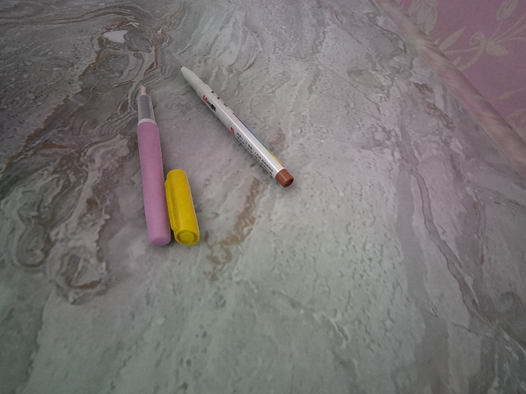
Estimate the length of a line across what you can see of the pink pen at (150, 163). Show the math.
True size: about 1.1 cm
Endpoints: (141, 165), (162, 162)
Size in pixels = sqrt((162 - 141)^2 + (165 - 162)^2) = 21 px
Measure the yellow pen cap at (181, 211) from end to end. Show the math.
True size: about 4.2 cm
Endpoints: (173, 169), (188, 245)
Size in pixels = sqrt((188 - 173)^2 + (245 - 169)^2) = 77 px
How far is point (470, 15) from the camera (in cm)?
33.5
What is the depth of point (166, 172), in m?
0.18
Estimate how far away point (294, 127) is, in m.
0.23
